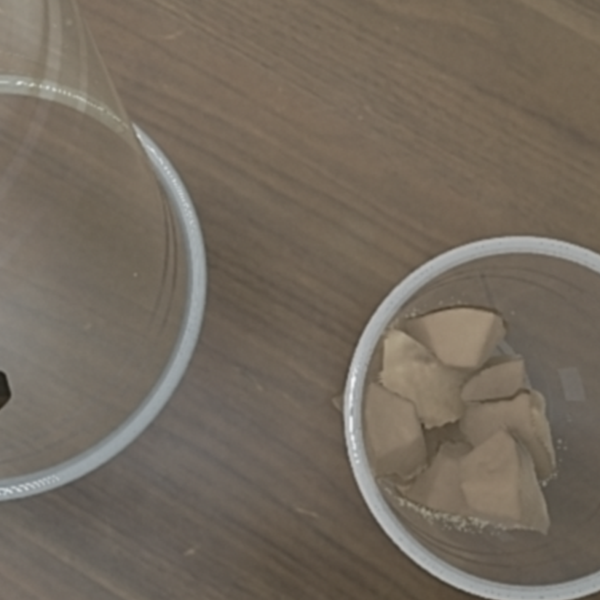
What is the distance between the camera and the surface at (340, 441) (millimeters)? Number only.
390

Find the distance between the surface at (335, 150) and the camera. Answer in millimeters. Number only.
399

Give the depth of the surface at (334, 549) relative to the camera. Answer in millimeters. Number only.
387

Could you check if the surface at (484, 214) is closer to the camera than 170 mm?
No

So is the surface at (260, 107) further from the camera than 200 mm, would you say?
Yes

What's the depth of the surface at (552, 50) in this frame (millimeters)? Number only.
412

